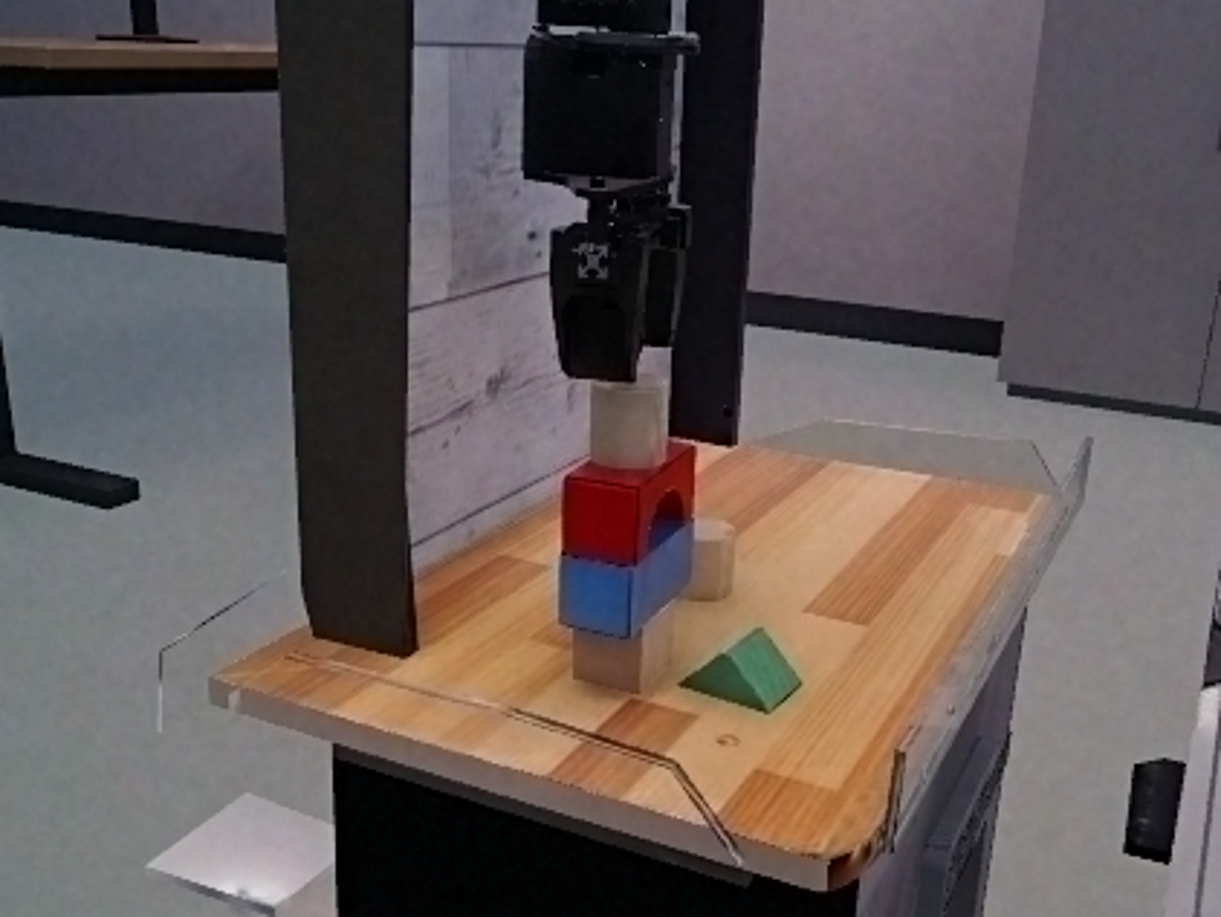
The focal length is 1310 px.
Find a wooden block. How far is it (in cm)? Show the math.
Location: (614, 669)
Edges: (573, 646), (673, 646)
Span in pixels = 673 − 573 = 100 px
True span ≈ 4.0 cm
Depth = focal length × true span ÷ span in pixels = 1310 × 4.0 ÷ 100 = 52.4 cm
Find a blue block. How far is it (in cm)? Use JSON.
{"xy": [606, 608], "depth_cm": 46.9}
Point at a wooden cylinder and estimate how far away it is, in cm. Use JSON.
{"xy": [637, 418], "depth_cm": 46.1}
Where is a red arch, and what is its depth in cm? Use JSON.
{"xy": [606, 519], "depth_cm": 45.8}
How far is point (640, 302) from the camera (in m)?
0.426
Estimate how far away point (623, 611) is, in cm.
46.6
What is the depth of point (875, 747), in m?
0.463
